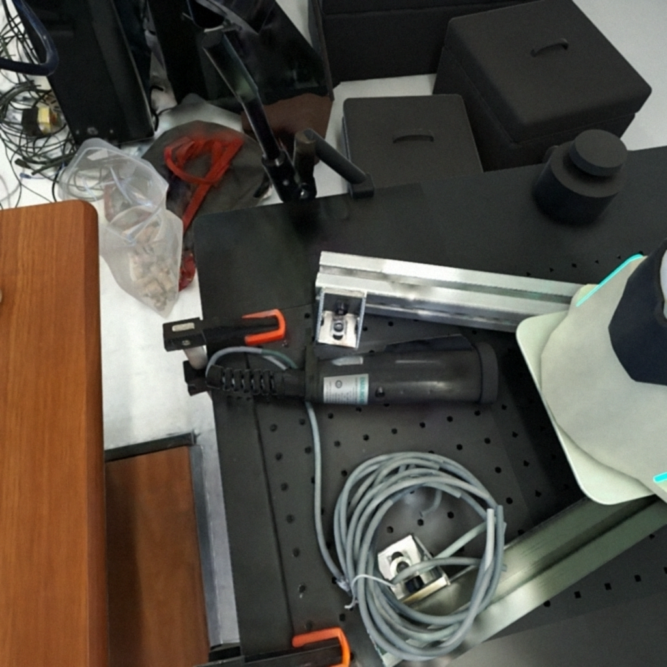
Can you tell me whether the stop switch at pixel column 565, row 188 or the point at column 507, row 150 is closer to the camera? stop switch at pixel column 565, row 188
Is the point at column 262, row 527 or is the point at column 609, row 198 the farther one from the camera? point at column 609, row 198
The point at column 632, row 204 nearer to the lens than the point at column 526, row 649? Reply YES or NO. NO
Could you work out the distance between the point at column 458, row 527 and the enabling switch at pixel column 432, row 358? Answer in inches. 5.4
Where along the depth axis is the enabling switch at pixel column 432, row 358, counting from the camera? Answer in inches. 17.0
